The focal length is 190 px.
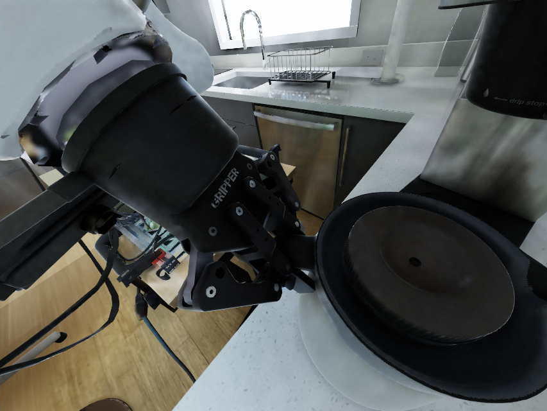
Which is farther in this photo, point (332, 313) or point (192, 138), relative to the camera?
point (332, 313)

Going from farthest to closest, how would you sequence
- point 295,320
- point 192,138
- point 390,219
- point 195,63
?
point 195,63, point 295,320, point 390,219, point 192,138

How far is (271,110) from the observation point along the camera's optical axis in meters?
1.146

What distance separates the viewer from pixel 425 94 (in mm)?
802

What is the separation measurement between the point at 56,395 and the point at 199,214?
172.8 cm

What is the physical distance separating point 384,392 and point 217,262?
151 millimetres

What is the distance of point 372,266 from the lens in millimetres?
121

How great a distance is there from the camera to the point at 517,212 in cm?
30.6

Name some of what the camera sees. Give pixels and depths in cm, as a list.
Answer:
- translucent grey panel (470,17): 74.9 cm
- dish rack (307,77): 113.3 cm

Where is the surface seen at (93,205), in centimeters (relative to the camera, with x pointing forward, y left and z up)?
(13.4, 12.6, 0.0)

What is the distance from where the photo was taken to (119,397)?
96.0 cm

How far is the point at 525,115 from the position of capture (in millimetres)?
168

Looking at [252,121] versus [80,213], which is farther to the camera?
[252,121]

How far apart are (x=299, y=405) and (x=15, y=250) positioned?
0.291m

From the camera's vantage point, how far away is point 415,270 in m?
0.126

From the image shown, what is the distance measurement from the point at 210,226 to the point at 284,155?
49.50 inches

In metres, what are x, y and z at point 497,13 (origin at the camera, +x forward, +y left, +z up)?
(0.158, -0.182, 0.156)

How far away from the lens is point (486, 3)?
0.136 m
